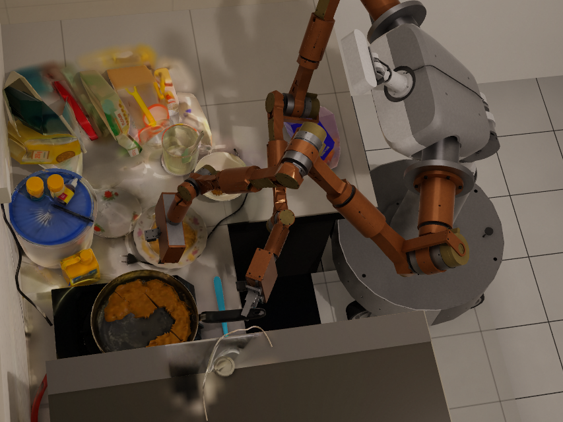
Give me the range from the camera to the clear cup near (x=183, y=166). [metres] Use a full sentence.
Along the camera's viewing axis, the clear cup near (x=183, y=166) is 2.97 m out.
Could you estimate how far the frying pan near (x=121, y=339) is from the camera in metres? Use a full sentence.
Seen from the camera, the frying pan near (x=121, y=339) lies at a depth of 2.65 m.
Order the spot at (x=17, y=285) and the spot at (x=504, y=278) by distance to the camera: which is closest? Use a full sentence.
Looking at the spot at (x=17, y=285) and the spot at (x=504, y=278), what sits nearer the lens is the spot at (x=17, y=285).
Estimate the real-world distance between the green food packet near (x=121, y=117) and the clear cup near (x=183, y=166). [metres] Reply in plain English.
Straight-line distance, the green food packet near (x=121, y=117) to the clear cup near (x=183, y=166): 0.22 m.
Checking: how far is the green food packet near (x=121, y=117) from my camera right now in metres? Use a full sentence.
The green food packet near (x=121, y=117) is at a depth of 2.92 m.
Which object has the greater depth, the yellow bottle near (x=89, y=275) or the spot at (x=342, y=405)? Use a full sentence.
Between the yellow bottle near (x=89, y=275) and the spot at (x=342, y=405), the more distant from the lens is the yellow bottle near (x=89, y=275).
Judging from the image, how far is the yellow bottle near (x=89, y=275) from the spot at (x=81, y=418) in metres? Use a full sentence.
In the real scene, the yellow bottle near (x=89, y=275) and the spot at (x=81, y=418) are separated by 0.77 m, point to point.
Which is nearer in depth, the spot at (x=289, y=94) or the spot at (x=499, y=194)? Use a full sentence.
Checking the spot at (x=289, y=94) against the spot at (x=499, y=194), the one with less depth is the spot at (x=289, y=94).
